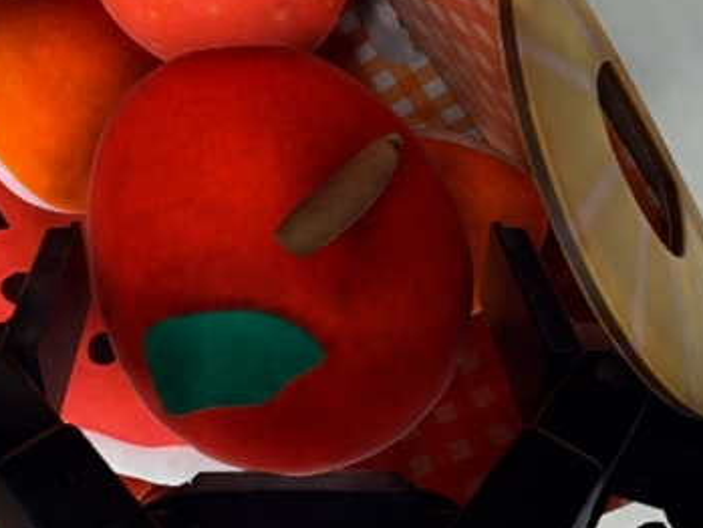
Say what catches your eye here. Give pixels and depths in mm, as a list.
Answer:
- red round toy (218, 194): 133 mm

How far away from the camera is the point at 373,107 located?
152 mm

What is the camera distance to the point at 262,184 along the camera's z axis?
13.4 cm

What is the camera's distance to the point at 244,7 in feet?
0.470

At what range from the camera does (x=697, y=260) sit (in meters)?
0.130

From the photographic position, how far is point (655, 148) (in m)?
0.126

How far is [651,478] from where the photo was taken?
0.136m

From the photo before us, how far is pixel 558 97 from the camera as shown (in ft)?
0.311
